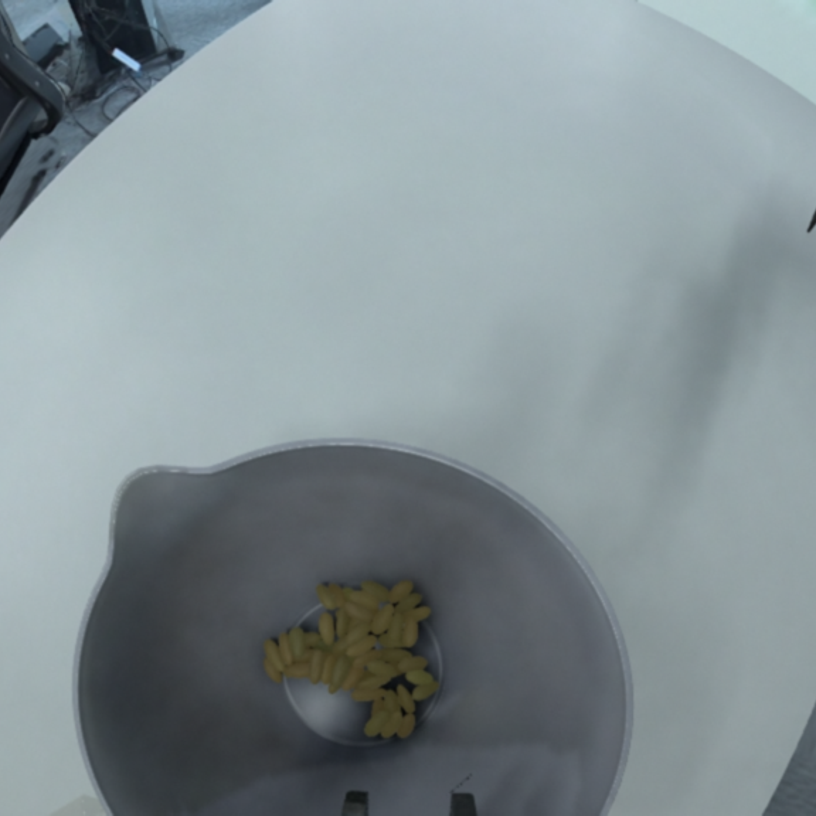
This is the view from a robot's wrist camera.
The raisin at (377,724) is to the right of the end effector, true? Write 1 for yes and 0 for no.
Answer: 0
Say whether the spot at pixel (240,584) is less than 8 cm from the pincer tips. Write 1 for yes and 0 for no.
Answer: 0
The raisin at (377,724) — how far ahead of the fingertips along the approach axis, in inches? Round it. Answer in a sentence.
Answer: In the gripper's forward direction, the gap from the tips to the raisin at (377,724) measures 4 in.
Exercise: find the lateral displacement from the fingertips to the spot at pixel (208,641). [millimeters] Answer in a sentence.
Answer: The lateral offset of the spot at pixel (208,641) from the gripper fingertips is 104 mm to the left.
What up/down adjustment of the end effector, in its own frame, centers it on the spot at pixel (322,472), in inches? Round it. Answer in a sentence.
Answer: The TCP, moving up or down in the gripper's own frame to center on the spot at pixel (322,472), needs to go 5 in up.
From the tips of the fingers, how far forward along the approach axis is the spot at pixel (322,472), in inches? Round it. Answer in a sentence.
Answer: The fingertips would draw level with the spot at pixel (322,472) after a forward move of 2 in.
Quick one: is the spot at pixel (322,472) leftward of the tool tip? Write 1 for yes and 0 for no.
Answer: 1
